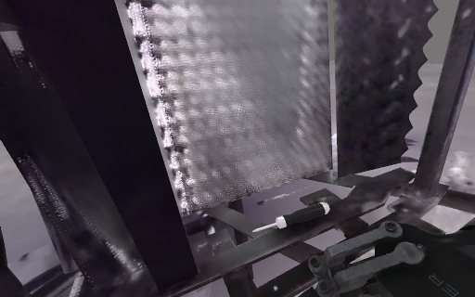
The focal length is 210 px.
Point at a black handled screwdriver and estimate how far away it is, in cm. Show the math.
Location: (287, 218)
Opposite edges: (252, 231), (329, 206)
Span in the image = sqrt((329 - 252)**2 + (231 - 206)**2) = 81 px
Actual span ~ 10.3 cm
Depth = focal length * actual span / span in the image = 210 * 10.3 / 81 = 26.7 cm
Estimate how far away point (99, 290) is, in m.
0.220
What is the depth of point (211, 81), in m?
0.175
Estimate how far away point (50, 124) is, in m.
0.154
